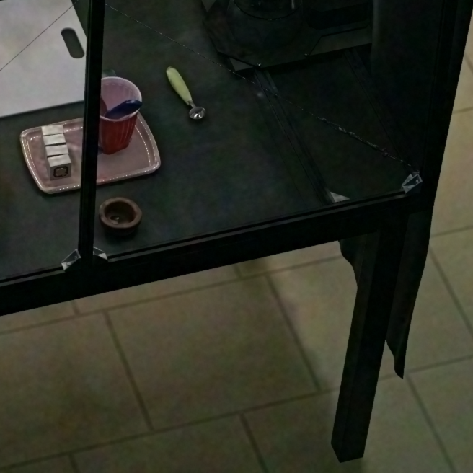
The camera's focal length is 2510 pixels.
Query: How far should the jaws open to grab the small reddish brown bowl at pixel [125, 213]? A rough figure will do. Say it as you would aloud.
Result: seven centimetres
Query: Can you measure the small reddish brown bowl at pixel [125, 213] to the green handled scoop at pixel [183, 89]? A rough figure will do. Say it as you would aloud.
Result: thirty centimetres
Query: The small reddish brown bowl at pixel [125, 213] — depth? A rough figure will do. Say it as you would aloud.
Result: four hundred eighteen centimetres
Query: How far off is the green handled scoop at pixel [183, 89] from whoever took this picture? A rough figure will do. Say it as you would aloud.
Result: four hundred thirty-seven centimetres
